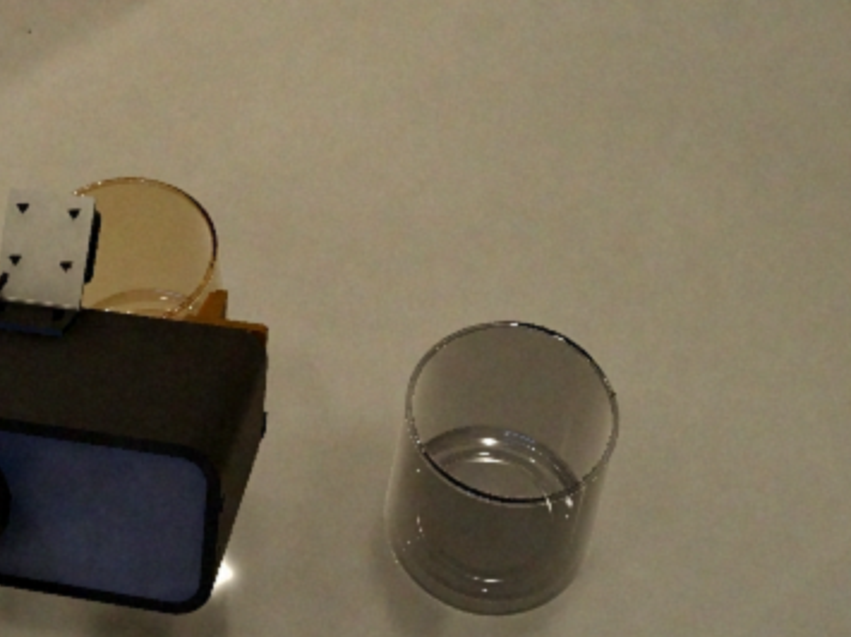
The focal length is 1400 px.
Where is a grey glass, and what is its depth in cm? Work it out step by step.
Pixel: (468, 439)
Edge pixels: (462, 612), (534, 325)
Size in the image = sqrt((534 - 462)^2 + (612 - 325)^2) = 296 px
True size ≈ 10.9 cm
Distance from the camera = focal length * true size / size in the image = 1400 * 10.9 / 296 = 51.6 cm
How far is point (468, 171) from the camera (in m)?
0.64
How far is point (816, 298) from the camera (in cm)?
59.0
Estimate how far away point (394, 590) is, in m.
0.53
